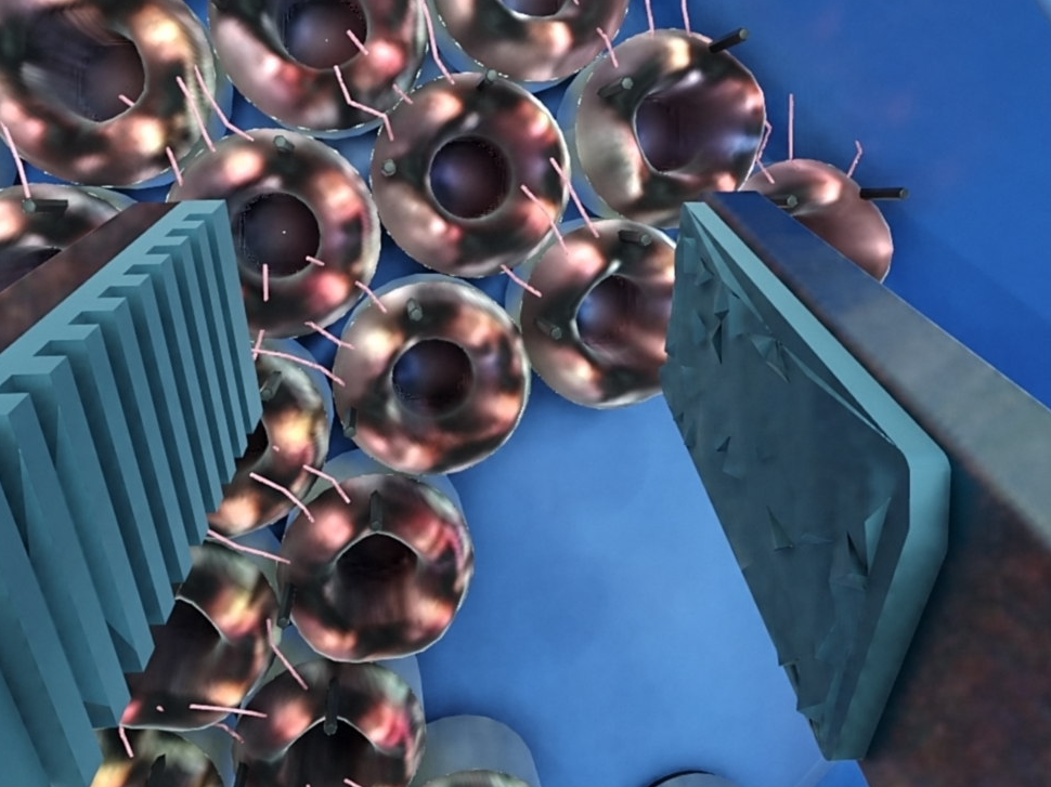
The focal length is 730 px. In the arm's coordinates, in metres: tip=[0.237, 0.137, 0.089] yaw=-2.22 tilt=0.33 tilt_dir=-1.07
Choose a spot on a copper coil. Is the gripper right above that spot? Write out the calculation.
Copper coil: pixel (349, 585)
Spot straight below the gripper: (414, 256)
Error right in the picture ≈ -0.015 m
Error up in the picture ≈ -0.061 m
Picture right, in the arm's axes = (cos(yaw), sin(yaw)) = (cos(-2.22), sin(-2.22)) = (-0.605, -0.797)
Picture up, in the arm's axes = (-sin(yaw), cos(yaw)) = (0.797, -0.605)
Move = error right * picture right + error up * picture up = -0.015 * (-0.605, -0.797) + (-0.061) * (0.797, -0.605) = (-0.040, 0.049) m
Goal = tip + move = (0.237, 0.137) + (-0.040, 0.049) = (0.197, 0.186) m
Distance to move = sqrt((-0.040)^2 + 0.049^2) = 0.063 m
Lined up (within 0.02 m)? 0.063 >= 0.02, so no
